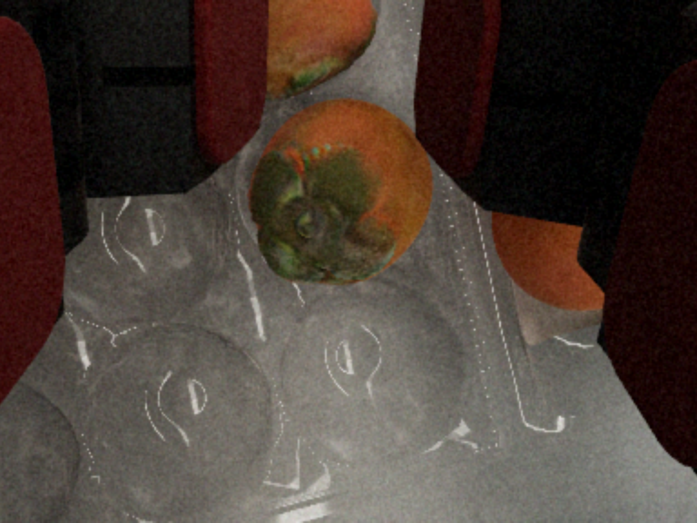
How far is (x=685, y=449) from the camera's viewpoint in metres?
0.07

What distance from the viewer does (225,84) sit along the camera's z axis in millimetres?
128

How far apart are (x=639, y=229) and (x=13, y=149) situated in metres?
0.06

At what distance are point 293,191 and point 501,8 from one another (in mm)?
63

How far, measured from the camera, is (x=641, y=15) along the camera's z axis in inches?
3.97

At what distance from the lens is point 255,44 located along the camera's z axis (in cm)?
13.9

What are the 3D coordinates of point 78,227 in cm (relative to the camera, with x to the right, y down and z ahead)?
(-3.8, -0.5, 11.3)

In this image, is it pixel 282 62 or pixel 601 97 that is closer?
pixel 601 97

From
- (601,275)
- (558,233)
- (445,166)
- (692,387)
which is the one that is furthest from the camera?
(558,233)

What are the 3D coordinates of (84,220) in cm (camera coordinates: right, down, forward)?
(-3.8, -0.6, 11.5)

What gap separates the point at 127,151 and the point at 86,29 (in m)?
0.02

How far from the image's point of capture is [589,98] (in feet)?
0.39

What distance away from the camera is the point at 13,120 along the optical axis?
0.07 meters

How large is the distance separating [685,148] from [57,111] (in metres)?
0.08

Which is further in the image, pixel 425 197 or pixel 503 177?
pixel 425 197

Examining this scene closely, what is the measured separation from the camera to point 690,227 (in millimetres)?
73

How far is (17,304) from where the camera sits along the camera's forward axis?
77 millimetres

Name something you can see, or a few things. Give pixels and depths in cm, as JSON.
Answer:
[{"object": "orange persimmon", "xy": [338, 224], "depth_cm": 16.7}]
